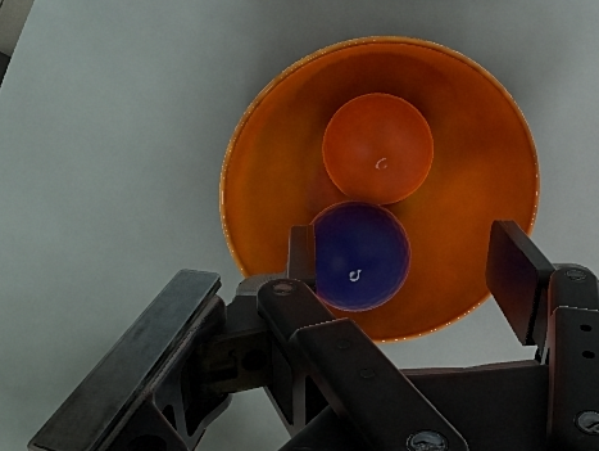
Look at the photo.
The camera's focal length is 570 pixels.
The distance between the lens and the blue ball at [381, 247] is 20 cm.
Out of pixel [67, 419] and pixel [141, 7], the one further from the camera is pixel [141, 7].
The distance from the camera to the orange ball at [377, 159] comes out to 20 cm.
The actual distance between the blue ball at [381, 247] and the orange ball at [377, 159] is close to 3 cm.
The distance between the lens and pixel [463, 188] is 23 cm.
Pixel [313, 447] is at a depth of 8 cm.
